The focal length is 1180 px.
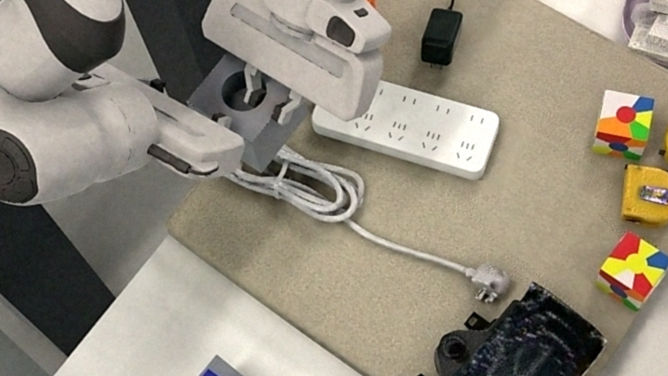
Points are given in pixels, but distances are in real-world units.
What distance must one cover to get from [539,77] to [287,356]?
1.516 feet

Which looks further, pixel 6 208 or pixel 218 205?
pixel 6 208

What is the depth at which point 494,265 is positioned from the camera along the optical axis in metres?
1.35

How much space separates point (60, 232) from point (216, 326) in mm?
573

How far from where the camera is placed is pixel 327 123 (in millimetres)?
1443

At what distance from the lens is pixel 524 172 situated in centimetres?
142.7

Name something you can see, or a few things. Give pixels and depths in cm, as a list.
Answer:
- white power strip [428, 123]: 143.2 cm

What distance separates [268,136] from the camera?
1.27m

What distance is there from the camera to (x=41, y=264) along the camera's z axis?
1908mm

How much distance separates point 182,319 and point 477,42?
506 mm

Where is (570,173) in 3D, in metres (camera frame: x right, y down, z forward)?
(0.280, -0.018, 1.422)

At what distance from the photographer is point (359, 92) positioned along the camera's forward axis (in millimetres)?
1174

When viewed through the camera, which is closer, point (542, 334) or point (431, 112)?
point (542, 334)

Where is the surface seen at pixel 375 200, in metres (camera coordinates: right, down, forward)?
(0.050, 0.015, 1.428)

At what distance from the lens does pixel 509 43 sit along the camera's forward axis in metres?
1.50

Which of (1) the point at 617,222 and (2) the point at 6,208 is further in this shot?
(2) the point at 6,208

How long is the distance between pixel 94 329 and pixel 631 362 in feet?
2.07

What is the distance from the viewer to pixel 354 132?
1435 mm
